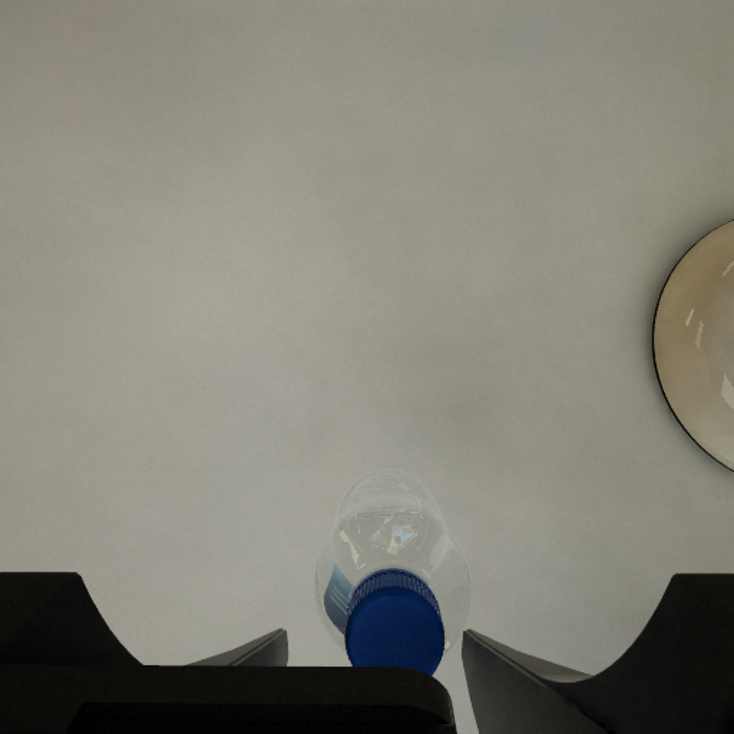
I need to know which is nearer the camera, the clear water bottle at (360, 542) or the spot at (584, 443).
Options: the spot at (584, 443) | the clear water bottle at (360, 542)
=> the clear water bottle at (360, 542)
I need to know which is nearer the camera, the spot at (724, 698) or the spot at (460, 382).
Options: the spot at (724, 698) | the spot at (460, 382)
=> the spot at (724, 698)
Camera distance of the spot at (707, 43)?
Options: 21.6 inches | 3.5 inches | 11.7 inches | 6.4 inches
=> 11.7 inches
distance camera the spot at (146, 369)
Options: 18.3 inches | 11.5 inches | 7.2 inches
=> 11.5 inches
